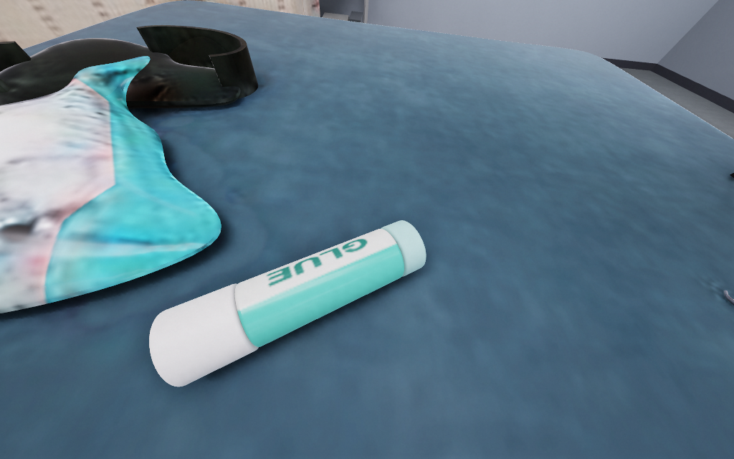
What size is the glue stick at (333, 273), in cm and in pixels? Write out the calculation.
True size ≈ 6.9 cm
Edge pixels: (240, 319), (418, 232)
Apparent size = √((418 - 240)² + (319 - 232)²) = 198 px
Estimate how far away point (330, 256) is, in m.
0.081
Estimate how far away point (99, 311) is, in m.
0.085
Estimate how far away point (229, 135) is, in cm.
15.5
